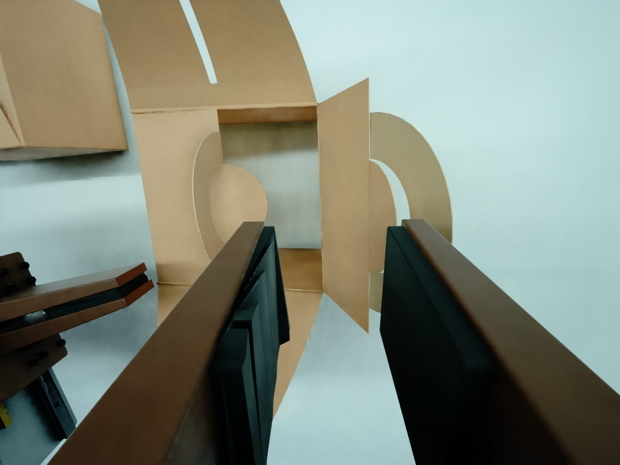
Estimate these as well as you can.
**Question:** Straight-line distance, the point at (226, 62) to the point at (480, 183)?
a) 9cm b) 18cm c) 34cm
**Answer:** b) 18cm

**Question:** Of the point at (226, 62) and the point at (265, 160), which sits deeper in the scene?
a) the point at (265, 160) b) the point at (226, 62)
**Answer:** a) the point at (265, 160)

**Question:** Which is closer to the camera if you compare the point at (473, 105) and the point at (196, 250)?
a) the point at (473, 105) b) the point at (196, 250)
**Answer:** b) the point at (196, 250)

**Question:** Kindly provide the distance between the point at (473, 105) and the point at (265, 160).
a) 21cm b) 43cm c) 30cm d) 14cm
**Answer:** d) 14cm

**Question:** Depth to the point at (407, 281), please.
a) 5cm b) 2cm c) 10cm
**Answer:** a) 5cm

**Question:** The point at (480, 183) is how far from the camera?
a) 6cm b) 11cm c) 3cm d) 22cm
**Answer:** d) 22cm

